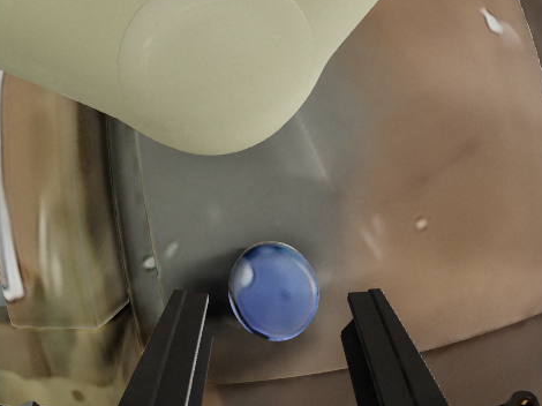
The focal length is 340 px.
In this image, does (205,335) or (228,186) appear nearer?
(205,335)

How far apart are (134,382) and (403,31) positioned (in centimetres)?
16.9

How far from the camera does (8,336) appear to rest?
10.6 cm

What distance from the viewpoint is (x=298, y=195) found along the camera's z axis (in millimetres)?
137

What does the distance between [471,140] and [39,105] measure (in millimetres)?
181

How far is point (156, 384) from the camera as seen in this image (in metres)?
0.07

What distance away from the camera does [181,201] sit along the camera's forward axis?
0.14m

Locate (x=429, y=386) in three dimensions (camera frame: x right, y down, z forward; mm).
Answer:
(41, 47, 73)

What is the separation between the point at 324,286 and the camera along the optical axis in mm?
138

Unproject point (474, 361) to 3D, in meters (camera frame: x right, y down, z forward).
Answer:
(0.107, 0.082, 0.144)

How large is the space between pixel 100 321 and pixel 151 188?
57 millimetres

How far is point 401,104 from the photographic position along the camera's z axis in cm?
13.7

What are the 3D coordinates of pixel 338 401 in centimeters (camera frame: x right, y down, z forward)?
(3.3, 9.5, 14.3)

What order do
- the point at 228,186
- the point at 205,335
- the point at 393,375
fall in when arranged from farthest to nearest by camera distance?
the point at 228,186, the point at 205,335, the point at 393,375

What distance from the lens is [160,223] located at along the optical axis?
13.6 centimetres

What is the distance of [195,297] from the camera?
4.35 inches

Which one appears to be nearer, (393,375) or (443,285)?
(393,375)

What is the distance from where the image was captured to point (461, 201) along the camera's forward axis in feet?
0.45

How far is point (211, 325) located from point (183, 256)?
0.03m

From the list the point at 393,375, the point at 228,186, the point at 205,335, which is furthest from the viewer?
the point at 228,186

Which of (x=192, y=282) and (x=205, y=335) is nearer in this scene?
(x=205, y=335)

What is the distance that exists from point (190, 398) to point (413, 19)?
17.7cm

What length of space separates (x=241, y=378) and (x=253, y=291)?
2.12 inches
